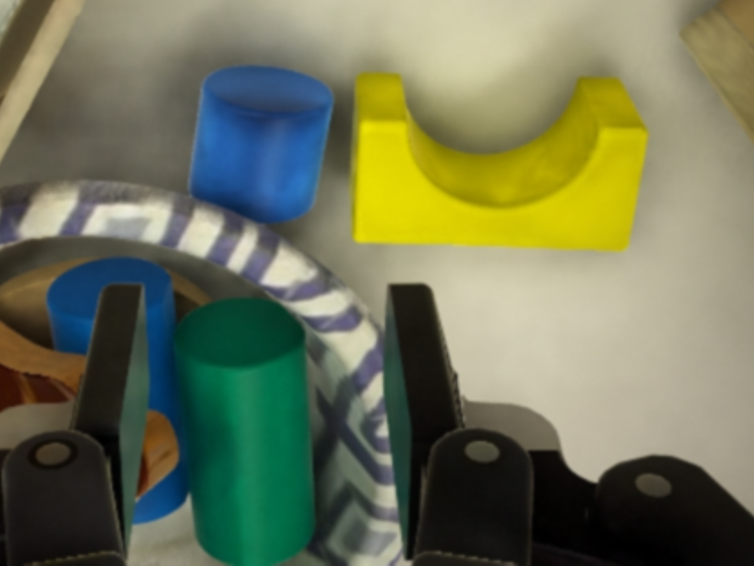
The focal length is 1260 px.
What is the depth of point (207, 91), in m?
0.272
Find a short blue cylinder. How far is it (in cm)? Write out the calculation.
Position in the image: (270, 149)
Edge pixels: (195, 131), (323, 155)
Span in pixels = √((323 - 195)² + (155 - 131)²) = 130 px
Actual span ≈ 2.9 cm
Depth = focal length · actual span / span in pixels = 1260 · 2.9 / 130 = 28.1 cm
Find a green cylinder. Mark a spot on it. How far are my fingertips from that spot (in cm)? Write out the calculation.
Where the fingertips would meet: at (267, 340), depth ≈ 19.4 cm
Green cylinder: at (246, 510), depth ≈ 30.0 cm
Ahead = object depth - fingertip depth = 30.0 - 19.4 = 10.6 cm
Right of the fingertips ≈ -0.5 cm
Down from the fingertips ≈ 5.2 cm
Total distance = √(ahead² + right² + down²) = √(10.6² + (-0.5)² + 5.2²) = 11.8 cm
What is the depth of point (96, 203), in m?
0.264
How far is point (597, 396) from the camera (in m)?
0.329
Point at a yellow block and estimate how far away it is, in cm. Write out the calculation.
Position in the image: (574, 207)
Edge pixels: (350, 155), (643, 165)
Span in pixels = √((643 - 350)² + (165 - 155)²) = 293 px
Actual span ≈ 6.1 cm
Depth = focal length · actual span / span in pixels = 1260 · 6.1 / 293 = 26.2 cm
